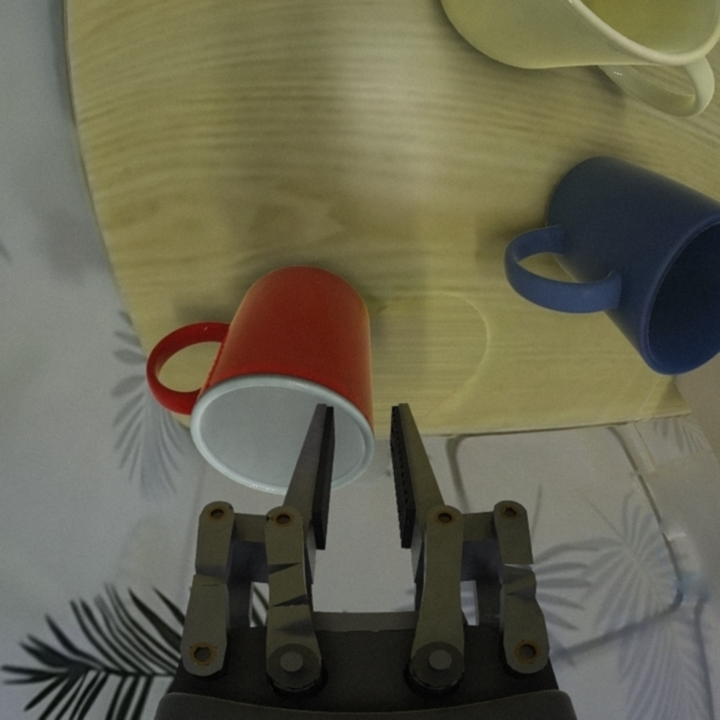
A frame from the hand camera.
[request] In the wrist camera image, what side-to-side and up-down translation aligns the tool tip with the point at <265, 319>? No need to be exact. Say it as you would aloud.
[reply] left four centimetres, up five centimetres
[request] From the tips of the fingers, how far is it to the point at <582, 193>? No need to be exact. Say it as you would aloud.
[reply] fifteen centimetres
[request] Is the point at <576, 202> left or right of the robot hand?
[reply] right
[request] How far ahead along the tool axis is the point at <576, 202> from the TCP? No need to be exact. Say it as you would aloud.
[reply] three centimetres
